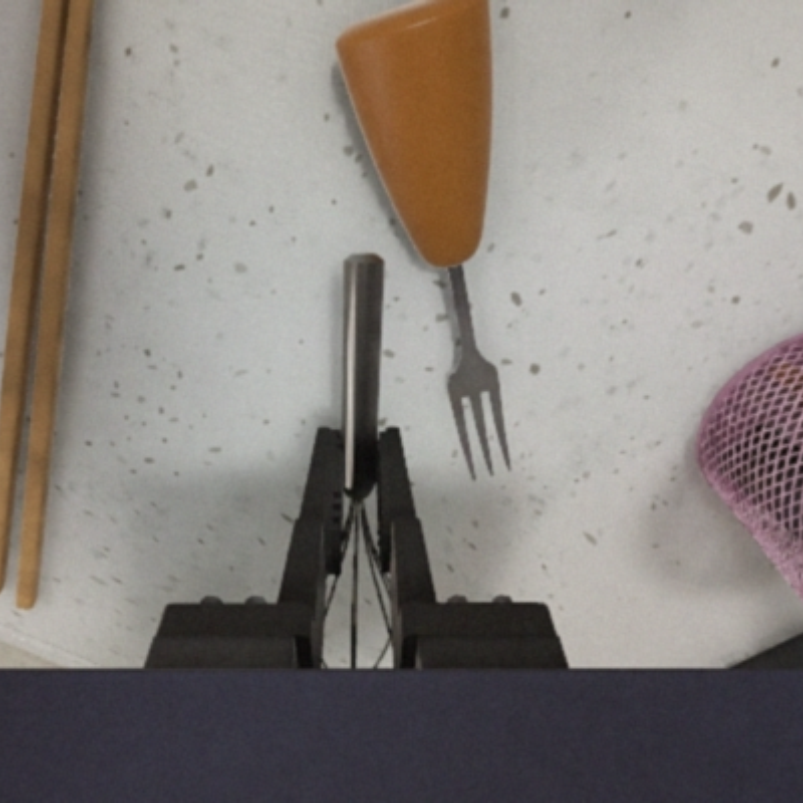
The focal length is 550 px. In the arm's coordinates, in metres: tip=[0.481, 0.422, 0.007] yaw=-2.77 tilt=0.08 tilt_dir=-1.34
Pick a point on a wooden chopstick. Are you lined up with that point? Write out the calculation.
Wooden chopstick: pixel (83, 25)
Where the gripper would land: (357, 387)
Error right in the picture ≈ -0.064 m
Error up in the picture ≈ 0.102 m
Picture right, in the arm's axes = (cos(yaw), sin(yaw)) = (cos(-2.77), sin(-2.77)) = (-0.932, -0.363)
Picture up, in the arm's axes = (-sin(yaw), cos(yaw)) = (0.363, -0.932)
Move = error right · picture right + error up · picture up = -0.064 · (-0.932, -0.363) + 0.102 · (0.363, -0.932) = (0.097, -0.072) m
Target = tip + move = (0.481, 0.422) + (0.097, -0.072) = (0.578, 0.350) m
Distance to move = √(0.097² + (-0.072)²) = 0.121 m
Lined up (within 0.02 m)? 0.121 ≥ 0.02, so no
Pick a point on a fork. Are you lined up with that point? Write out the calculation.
Fork: pixel (424, 105)
Where the gripper would land: (357, 387)
Error right in the picture ≈ 0.014 m
Error up in the picture ≈ 0.087 m
Picture right, in the arm's axes = (cos(yaw), sin(yaw)) = (cos(-2.77), sin(-2.77)) = (-0.932, -0.363)
Picture up, in the arm's axes = (-sin(yaw), cos(yaw)) = (0.363, -0.932)
Move = error right · picture right + error up · picture up = 0.014 · (-0.932, -0.363) + 0.087 · (0.363, -0.932) = (0.019, -0.086) m
Target = tip + move = (0.481, 0.422) + (0.019, -0.086) = (0.500, 0.336) m
Distance to move = √(0.019² + (-0.086)²) = 0.088 m
Lined up (within 0.02 m)? 0.088 ≥ 0.02, so no
